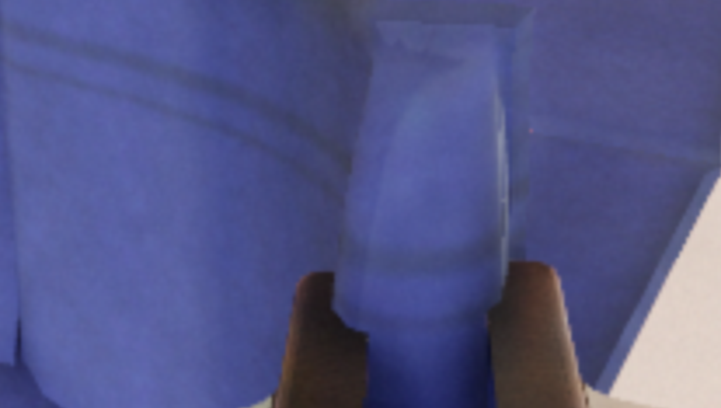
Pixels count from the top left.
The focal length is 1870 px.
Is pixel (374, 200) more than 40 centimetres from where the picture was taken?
No
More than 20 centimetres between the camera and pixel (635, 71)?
Yes
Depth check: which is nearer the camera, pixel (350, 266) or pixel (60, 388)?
Pixel (350, 266)
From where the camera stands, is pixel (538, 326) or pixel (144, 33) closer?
Pixel (538, 326)
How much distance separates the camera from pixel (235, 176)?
18.9 centimetres
